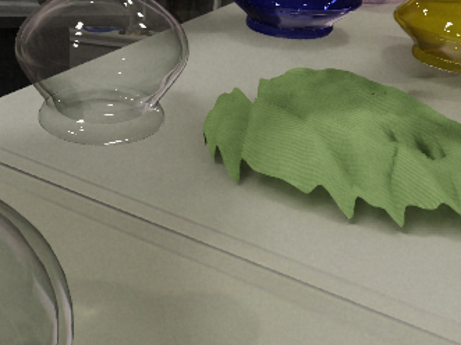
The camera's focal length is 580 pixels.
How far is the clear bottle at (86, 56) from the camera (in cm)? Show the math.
True size ≈ 9.9 cm
Endpoints: (36, 89), (164, 8)
Size in the image = √((164 - 36)² + (89 - 8)²) = 151 px
Distance from the camera = focal length · true size / size in the image = 580 · 9.9 / 151 = 38.0 cm
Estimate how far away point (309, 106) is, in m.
0.370
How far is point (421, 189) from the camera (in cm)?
31.0
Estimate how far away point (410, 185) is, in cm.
31.1
